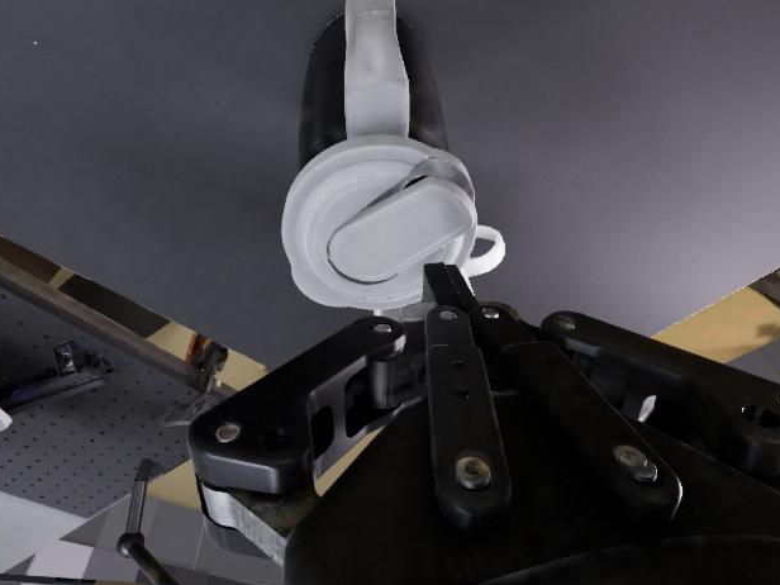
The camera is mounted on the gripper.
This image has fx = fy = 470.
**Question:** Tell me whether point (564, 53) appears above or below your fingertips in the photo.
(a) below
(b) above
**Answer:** (b) above

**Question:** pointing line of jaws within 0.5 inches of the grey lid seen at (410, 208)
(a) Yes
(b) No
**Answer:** (b) No

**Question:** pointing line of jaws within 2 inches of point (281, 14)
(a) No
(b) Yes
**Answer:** (a) No

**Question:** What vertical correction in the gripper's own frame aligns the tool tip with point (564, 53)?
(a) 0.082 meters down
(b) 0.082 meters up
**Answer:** (b) 0.082 meters up

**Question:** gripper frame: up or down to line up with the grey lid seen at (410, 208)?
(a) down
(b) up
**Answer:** (b) up

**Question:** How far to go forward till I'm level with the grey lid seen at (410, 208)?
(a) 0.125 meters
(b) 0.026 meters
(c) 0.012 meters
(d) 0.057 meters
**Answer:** (b) 0.026 meters

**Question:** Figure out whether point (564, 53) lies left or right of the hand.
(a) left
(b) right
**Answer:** (b) right

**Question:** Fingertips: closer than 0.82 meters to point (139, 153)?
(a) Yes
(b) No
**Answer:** (a) Yes

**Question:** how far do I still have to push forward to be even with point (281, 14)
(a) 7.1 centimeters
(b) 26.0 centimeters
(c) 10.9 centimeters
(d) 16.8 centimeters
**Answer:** (b) 26.0 centimeters

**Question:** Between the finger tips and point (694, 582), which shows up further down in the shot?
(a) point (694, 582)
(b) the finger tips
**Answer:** (a) point (694, 582)

